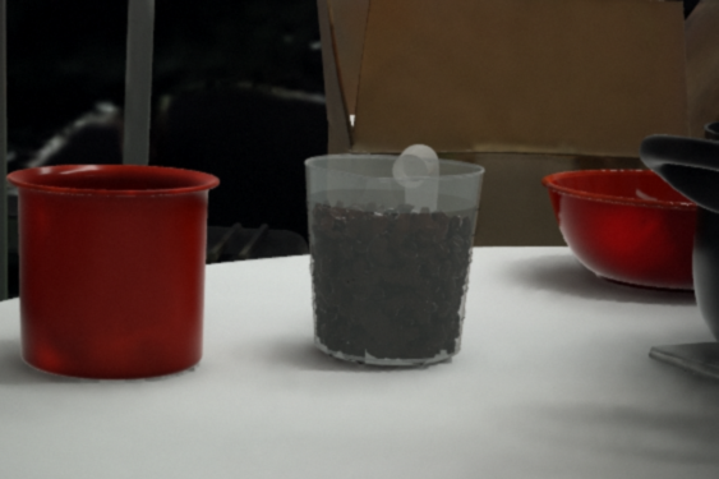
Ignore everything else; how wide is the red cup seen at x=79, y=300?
roughly 0.078 meters
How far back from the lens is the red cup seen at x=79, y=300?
Depth: 0.684 meters.
